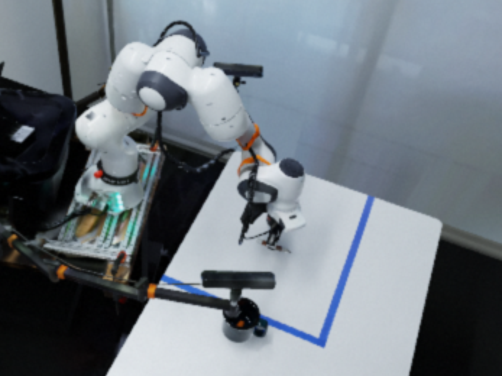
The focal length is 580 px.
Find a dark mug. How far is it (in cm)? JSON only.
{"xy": [237, 336], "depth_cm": 159.7}
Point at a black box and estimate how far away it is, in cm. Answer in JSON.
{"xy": [7, 132], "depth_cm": 174.3}
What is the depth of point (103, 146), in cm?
160.8
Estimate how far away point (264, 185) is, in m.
1.536
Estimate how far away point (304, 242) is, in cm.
186.7
